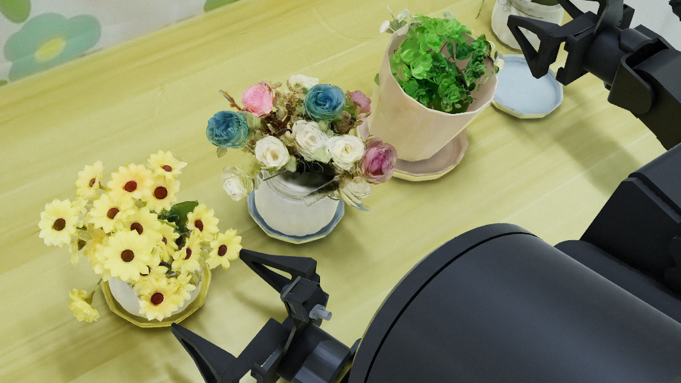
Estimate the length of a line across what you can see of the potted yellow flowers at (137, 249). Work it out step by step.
True span ≈ 15.3 cm
Opposite edges: (80, 171), (182, 310)
Span in the image = √((182 − 80)² + (310 − 171)²) = 172 px
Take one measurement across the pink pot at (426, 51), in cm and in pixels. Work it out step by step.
True span ≈ 17.0 cm
Opposite edges: (426, 158), (447, 10)
Span in the image = √((447 − 426)² + (158 − 10)²) = 149 px
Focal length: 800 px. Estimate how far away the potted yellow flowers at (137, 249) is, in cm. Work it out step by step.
Distance = focal length × true span / span in the image = 800 × 15.3 / 172 = 71.2 cm
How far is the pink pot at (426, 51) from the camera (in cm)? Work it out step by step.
Distance = focal length × true span / span in the image = 800 × 17.0 / 149 = 91.3 cm
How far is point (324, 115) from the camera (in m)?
0.752
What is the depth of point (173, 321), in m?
0.782
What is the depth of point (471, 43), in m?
0.880
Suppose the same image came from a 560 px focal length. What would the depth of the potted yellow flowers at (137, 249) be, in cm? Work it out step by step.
Distance = focal length × true span / span in the image = 560 × 15.3 / 172 = 49.8 cm
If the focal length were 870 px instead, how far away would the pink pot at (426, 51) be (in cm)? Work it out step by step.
Distance = focal length × true span / span in the image = 870 × 17.0 / 149 = 99.3 cm
